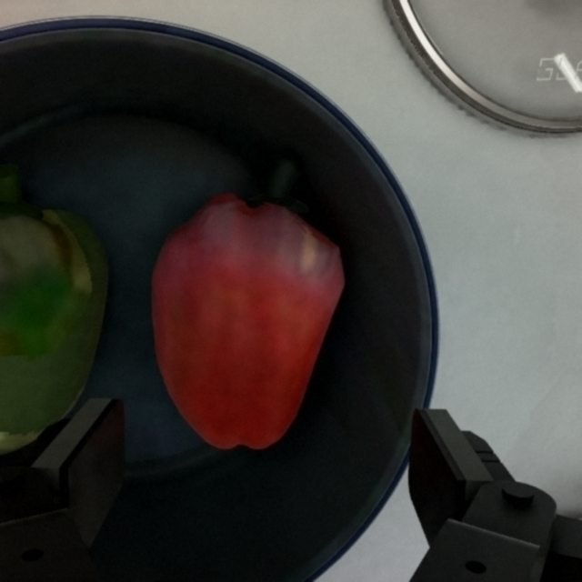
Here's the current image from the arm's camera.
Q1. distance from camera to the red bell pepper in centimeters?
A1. The image puts the red bell pepper at a depth of 19.0 cm.

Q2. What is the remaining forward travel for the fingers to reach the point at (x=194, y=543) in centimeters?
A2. The forward distance from the fingertips along the tool axis to the point at (x=194, y=543) is 6.0 cm.

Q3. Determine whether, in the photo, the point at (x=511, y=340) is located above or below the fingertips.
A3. The point at (x=511, y=340) appears above the fingertips in the photo.

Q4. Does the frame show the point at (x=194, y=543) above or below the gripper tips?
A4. The point at (x=194, y=543) appears below the gripper tips in the frame.

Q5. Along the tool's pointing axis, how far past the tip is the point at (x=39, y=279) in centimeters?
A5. Along the tool axis, the point at (x=39, y=279) sits beyond the tool tip by 3.8 cm.

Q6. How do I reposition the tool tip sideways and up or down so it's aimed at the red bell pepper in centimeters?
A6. To point right at the red bell pepper, I need to shift 0.6 cm left and 2.0 cm up.

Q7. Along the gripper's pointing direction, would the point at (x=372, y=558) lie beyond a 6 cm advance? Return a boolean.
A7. True

